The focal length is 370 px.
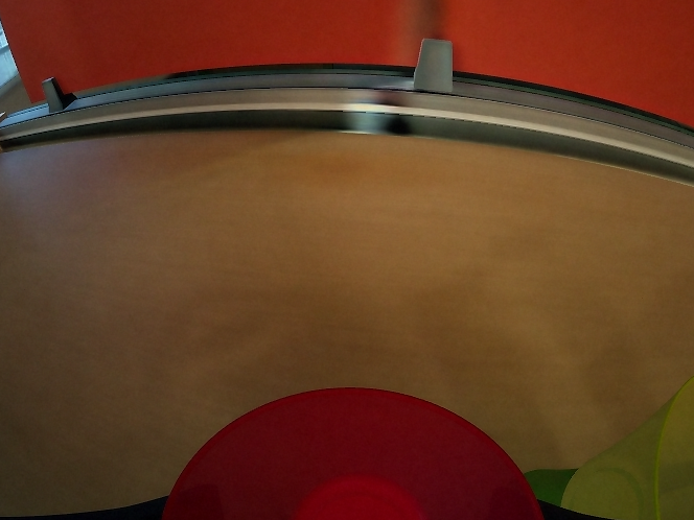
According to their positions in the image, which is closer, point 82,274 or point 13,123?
point 82,274

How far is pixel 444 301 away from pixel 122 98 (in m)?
0.58

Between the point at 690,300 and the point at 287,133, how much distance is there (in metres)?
0.53

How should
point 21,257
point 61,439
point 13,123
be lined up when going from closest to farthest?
point 61,439 → point 21,257 → point 13,123

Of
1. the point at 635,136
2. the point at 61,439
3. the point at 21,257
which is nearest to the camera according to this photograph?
the point at 61,439

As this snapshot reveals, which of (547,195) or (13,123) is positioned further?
(13,123)

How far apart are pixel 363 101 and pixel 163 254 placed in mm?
310

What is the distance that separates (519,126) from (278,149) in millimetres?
319

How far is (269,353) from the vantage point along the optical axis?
27.3 cm

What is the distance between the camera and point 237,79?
486mm

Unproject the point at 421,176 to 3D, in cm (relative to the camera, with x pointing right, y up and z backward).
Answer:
(8.3, 9.3, -40.0)

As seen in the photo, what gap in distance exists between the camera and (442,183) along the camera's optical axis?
39.2 cm

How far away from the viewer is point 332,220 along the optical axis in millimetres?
361

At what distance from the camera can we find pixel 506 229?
34.5 cm

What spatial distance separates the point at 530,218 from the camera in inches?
13.93

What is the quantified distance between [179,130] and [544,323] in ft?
1.84

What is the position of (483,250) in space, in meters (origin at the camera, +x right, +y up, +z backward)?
(0.127, 0.009, -0.329)

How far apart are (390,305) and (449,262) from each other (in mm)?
71

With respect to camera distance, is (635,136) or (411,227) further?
(635,136)

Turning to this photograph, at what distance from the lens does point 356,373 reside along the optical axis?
26.1cm

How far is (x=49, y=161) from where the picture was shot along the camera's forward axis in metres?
0.50

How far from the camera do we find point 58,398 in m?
0.24

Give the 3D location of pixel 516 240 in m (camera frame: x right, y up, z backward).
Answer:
(0.166, 0.019, -0.335)
